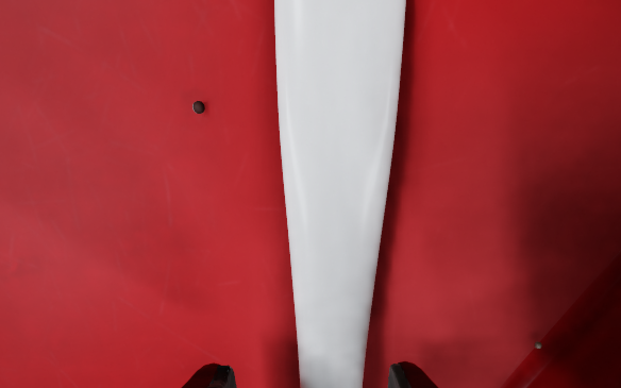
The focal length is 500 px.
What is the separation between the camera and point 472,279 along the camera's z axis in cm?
10.1

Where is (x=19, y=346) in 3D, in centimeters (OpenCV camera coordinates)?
(-6.2, 3.3, 10.7)

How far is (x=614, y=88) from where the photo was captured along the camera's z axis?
0.09 metres

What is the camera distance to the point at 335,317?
0.303ft

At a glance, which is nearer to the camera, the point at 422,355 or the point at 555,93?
the point at 555,93

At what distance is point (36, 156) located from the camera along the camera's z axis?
3.58 inches

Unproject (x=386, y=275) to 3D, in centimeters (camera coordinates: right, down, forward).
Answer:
(1.5, 1.7, 10.0)

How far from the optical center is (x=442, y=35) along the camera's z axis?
83 mm

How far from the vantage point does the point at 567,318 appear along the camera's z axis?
104 mm

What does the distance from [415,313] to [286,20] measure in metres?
0.06

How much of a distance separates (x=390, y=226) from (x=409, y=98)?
0.082ft

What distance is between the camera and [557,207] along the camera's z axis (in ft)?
0.31

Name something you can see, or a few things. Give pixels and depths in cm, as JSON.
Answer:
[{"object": "white spoon", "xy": [341, 44], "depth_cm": 7.7}]

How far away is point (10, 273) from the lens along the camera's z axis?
10.0 cm

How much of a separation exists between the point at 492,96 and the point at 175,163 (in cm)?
5.8

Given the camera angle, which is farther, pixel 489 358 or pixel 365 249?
pixel 489 358

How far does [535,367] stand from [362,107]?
0.235 feet
